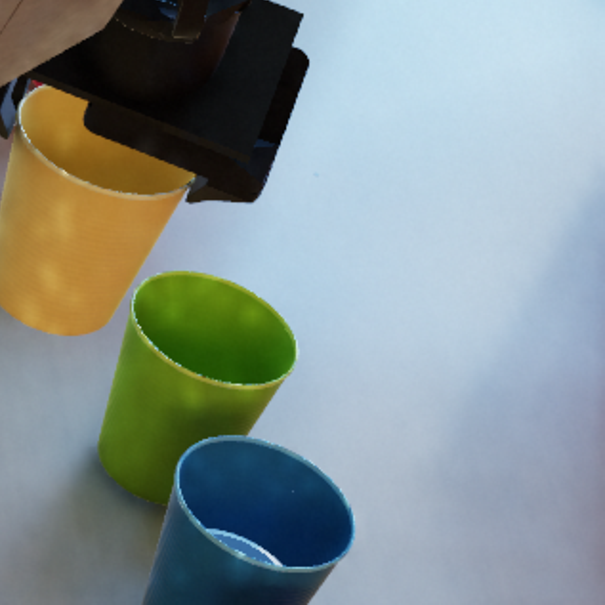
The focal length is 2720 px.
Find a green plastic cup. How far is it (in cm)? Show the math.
Position in the image: (180, 340)
Edges: (110, 475), (244, 287)
Size in the image = √((244 − 110)² + (475 − 287)²) = 231 px
Real size ≈ 10.1 cm
Distance = focal length × real size / size in the image = 2720 × 10.1 / 231 = 118.9 cm
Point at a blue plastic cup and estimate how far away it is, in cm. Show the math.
Position in the image: (233, 506)
Edges: (164, 520), (354, 520)
Size in the image = 354 − 164 = 190 px
Real size ≈ 7.7 cm
Distance = focal length × real size / size in the image = 2720 × 7.7 / 190 = 110.2 cm
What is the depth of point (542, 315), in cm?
139.9
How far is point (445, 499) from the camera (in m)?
1.252
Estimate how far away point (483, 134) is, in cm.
153.0
